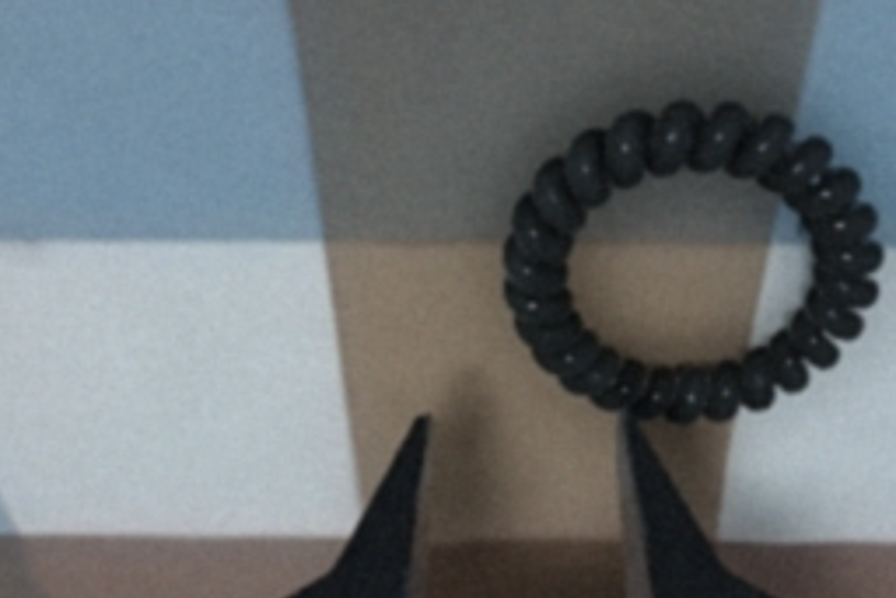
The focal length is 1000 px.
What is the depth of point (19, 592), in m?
0.194
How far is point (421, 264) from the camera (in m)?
0.146
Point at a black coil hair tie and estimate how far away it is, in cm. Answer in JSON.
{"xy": [659, 141], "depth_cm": 12.2}
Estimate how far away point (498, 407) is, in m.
0.163
